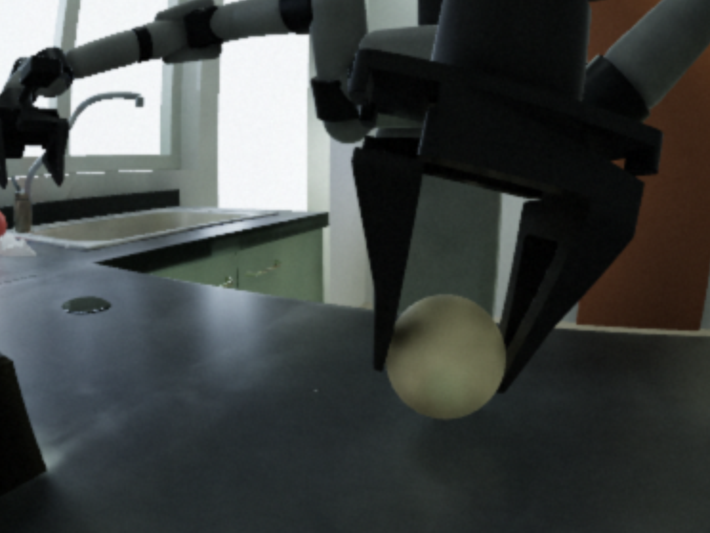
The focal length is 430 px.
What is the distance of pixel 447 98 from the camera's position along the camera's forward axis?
11.0cm

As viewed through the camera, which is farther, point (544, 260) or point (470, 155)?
point (544, 260)

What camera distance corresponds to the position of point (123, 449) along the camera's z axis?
142 mm

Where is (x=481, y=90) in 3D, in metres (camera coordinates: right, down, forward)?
(0.035, -0.048, 0.108)

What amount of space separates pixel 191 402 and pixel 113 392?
0.043 m

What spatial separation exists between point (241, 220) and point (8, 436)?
2.542ft

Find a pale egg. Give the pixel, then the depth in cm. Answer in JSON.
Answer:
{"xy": [466, 365], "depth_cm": 12.9}

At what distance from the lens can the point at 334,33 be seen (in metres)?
0.517

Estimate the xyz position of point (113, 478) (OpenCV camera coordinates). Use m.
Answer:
(-0.086, 0.077, 0.125)

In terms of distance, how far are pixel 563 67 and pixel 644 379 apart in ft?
0.561

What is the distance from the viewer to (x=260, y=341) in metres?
0.260

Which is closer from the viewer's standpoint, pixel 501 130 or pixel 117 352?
pixel 501 130

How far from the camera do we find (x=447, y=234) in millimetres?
535

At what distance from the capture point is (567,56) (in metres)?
0.112

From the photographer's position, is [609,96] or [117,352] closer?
[117,352]

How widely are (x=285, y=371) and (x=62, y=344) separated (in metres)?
0.150

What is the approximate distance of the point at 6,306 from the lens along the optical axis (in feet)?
0.930

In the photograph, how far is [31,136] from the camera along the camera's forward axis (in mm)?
440
